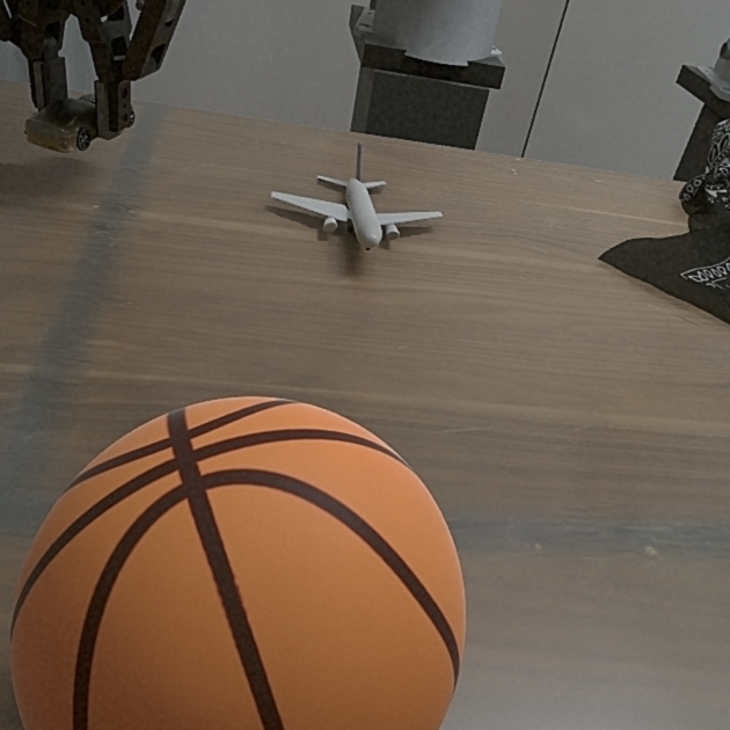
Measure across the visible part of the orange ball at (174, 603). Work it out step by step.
Physical span ≈ 10.3 cm
Endpoints: (13, 603), (465, 603)
Span in the image = 465 - 13 = 452 px
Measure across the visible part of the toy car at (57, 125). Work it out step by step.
Physical span ≈ 4.2 cm
Endpoints: (24, 130), (94, 120)
Span in the image = sqrt((94 - 24)^2 + (130 - 120)^2) = 71 px
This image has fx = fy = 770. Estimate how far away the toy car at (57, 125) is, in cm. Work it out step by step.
Depth = focal length * physical span / span in the image = 770 * 4.2 / 71 = 45.5 cm
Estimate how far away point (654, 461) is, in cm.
39.2
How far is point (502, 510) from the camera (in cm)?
34.2
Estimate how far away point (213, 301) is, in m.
0.433
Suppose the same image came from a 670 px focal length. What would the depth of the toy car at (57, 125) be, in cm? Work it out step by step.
Depth = focal length * physical span / span in the image = 670 * 4.2 / 71 = 39.6 cm
